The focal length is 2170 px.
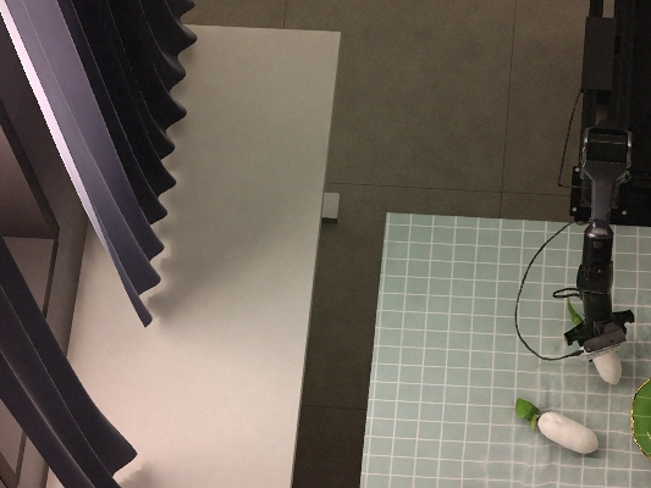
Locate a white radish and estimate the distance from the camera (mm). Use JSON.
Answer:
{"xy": [584, 442], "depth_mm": 4290}

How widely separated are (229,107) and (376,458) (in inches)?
34.82

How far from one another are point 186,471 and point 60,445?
606 millimetres

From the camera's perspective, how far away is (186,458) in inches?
173.88

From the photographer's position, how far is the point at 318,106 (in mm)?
4731

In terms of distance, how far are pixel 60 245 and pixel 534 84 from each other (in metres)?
1.549

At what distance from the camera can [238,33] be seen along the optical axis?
15.830 feet

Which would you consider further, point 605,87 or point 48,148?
point 605,87

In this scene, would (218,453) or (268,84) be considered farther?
(268,84)

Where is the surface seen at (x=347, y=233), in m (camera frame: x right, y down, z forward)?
(0.055, -0.026, 5.405)

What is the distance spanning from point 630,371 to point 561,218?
1.031 metres

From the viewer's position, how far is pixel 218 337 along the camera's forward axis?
178.04 inches

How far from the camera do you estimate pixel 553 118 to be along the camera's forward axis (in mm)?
5491

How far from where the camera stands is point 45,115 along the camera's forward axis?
146.75 inches

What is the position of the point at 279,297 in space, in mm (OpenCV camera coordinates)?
(-97, 112, 4549)

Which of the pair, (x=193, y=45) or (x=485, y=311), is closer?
(x=485, y=311)

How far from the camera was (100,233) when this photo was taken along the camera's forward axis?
417.7 centimetres

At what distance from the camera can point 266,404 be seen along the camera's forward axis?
4.451m
